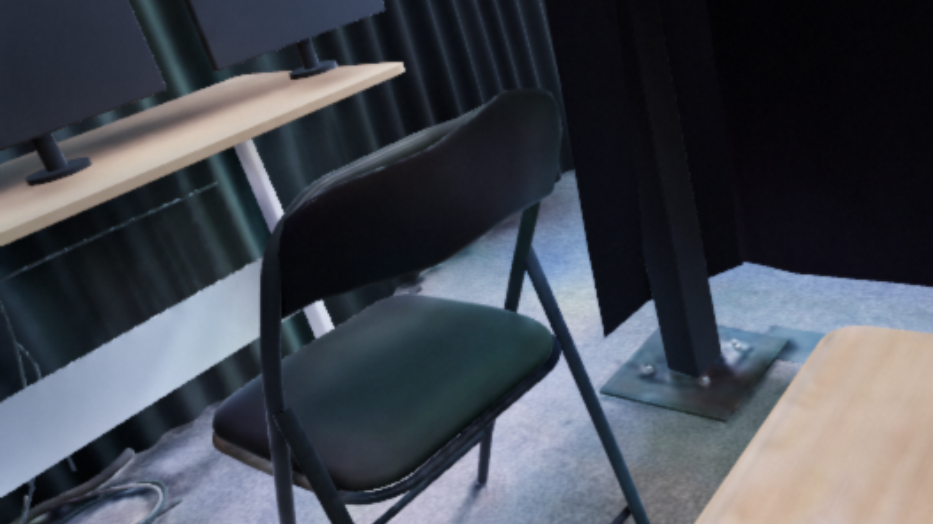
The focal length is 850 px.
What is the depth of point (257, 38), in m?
1.622
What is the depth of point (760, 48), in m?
1.533
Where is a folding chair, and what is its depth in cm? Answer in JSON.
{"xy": [425, 388], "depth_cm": 109.1}
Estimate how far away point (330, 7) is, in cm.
174.6
